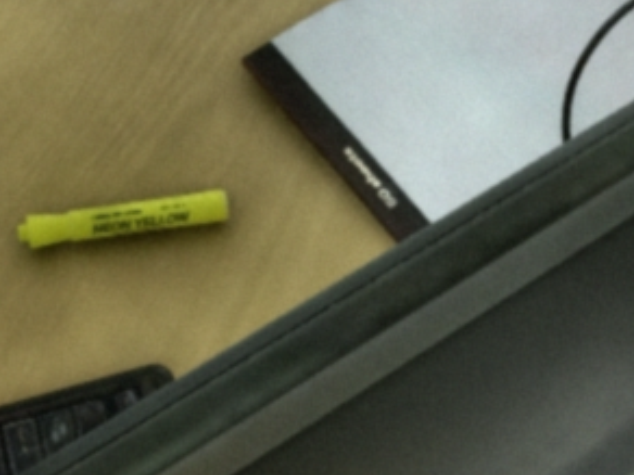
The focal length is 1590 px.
camera proximity the spot at pixel <389, 348> vs the yellow highlighter at pixel <157, 209>: The spot at pixel <389, 348>
viewer distance to the spot at pixel <585, 226>: 36.9 cm
depth to the spot at pixel <374, 137>: 95.6 cm
depth to the spot at pixel <53, 202>: 93.0 cm
viewer distance to the spot at pixel <313, 226>: 93.7 cm
the spot at pixel <107, 304> observed depth: 90.1 cm
the spot at pixel <500, 148> depth estimate: 96.3 cm
